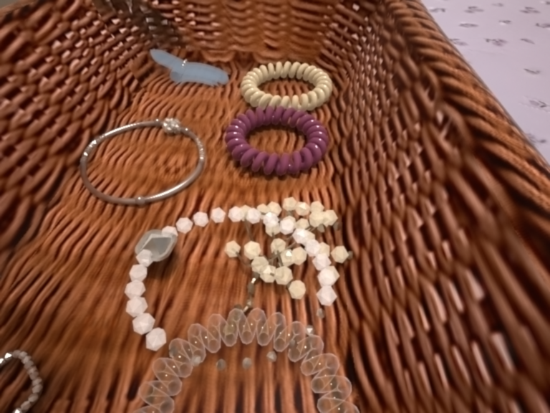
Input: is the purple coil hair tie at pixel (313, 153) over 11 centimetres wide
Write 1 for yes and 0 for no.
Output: 0
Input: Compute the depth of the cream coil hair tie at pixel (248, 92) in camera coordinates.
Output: roughly 17.2 centimetres
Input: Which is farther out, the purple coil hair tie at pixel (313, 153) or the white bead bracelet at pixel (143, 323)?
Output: the purple coil hair tie
